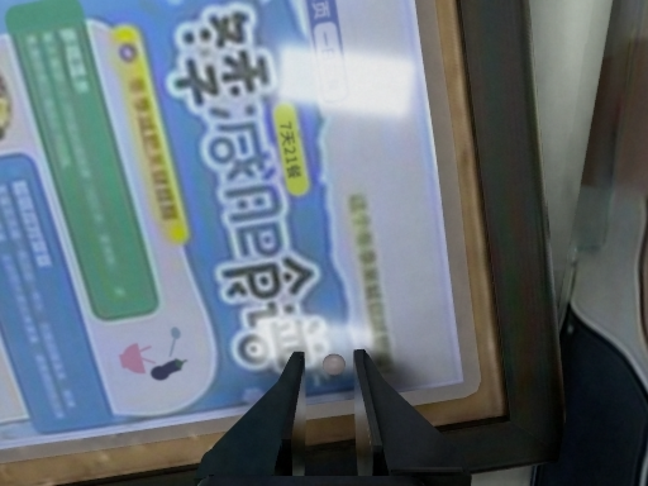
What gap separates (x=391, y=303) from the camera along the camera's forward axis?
0.213 meters

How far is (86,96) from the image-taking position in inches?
7.70

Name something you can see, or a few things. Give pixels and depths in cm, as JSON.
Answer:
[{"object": "cork board", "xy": [498, 441], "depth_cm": 22.3}]

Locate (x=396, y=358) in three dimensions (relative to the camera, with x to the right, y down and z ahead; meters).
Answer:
(0.032, 0.051, 0.218)

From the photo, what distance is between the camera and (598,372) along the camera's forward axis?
19.7cm

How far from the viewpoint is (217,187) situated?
7.99 inches

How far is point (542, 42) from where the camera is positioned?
201 mm

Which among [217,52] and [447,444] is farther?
[217,52]

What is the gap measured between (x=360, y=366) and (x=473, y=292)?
2.36 inches

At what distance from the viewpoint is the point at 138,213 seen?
0.205 metres

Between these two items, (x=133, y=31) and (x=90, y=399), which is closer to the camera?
(x=133, y=31)

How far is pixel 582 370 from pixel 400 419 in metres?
0.097

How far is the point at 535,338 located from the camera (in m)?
0.212

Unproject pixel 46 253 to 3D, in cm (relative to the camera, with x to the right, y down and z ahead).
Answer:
(-11.6, 0.5, 21.0)

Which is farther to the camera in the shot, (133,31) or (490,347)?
(490,347)

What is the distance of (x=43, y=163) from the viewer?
201mm

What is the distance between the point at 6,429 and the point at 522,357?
232mm

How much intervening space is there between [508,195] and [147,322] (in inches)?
6.28
